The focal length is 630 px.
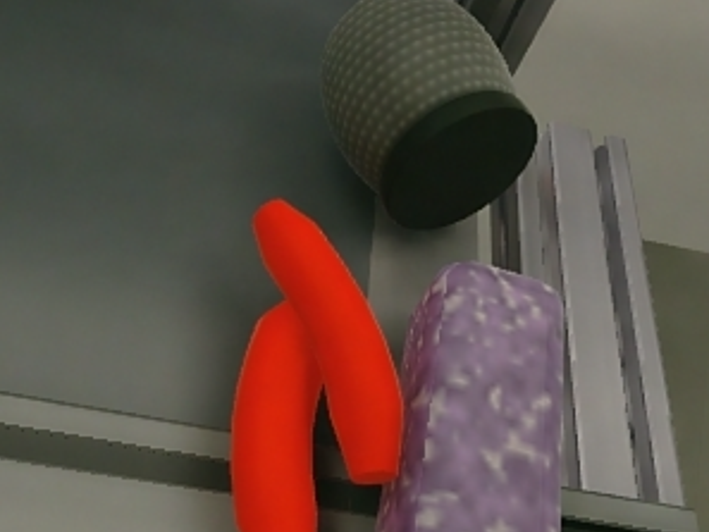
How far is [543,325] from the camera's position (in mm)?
181

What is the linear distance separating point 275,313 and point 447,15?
11.2 centimetres

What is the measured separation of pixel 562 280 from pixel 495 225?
5.0 centimetres

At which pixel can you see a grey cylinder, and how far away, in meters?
[387, 63], 0.207 meters

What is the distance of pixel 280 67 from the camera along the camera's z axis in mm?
278

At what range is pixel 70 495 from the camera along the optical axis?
0.529 ft

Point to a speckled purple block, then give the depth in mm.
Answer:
[461,506], 144 mm

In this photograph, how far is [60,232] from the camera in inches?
8.20

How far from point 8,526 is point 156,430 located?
0.148ft

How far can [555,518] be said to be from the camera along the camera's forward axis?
0.493 feet

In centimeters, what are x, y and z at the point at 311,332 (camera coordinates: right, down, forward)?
(-1.3, 2.0, 17.5)

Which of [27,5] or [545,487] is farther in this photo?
[27,5]

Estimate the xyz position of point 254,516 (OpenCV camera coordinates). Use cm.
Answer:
(-2.5, 6.4, 14.9)

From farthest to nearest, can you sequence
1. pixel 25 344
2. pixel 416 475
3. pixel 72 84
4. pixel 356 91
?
1. pixel 72 84
2. pixel 356 91
3. pixel 25 344
4. pixel 416 475

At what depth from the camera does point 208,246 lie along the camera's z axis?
21.9 centimetres

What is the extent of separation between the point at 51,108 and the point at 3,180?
3.7cm

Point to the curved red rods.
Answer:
(282, 404)

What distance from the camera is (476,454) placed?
153 mm

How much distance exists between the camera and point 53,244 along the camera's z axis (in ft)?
0.67

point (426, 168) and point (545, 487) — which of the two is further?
point (426, 168)
